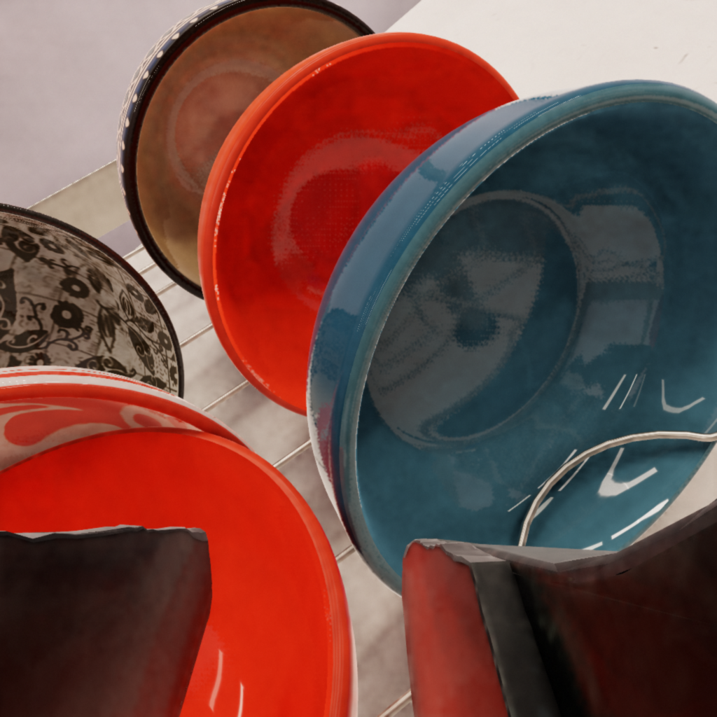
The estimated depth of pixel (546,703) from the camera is 1.4 inches.
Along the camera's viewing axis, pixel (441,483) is 6.7 inches out.
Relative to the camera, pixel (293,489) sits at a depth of 4.7 inches.
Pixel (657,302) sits 6.8 inches from the camera.
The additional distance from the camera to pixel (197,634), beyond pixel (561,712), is 2.2 inches.
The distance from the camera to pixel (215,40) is 9.2 inches.
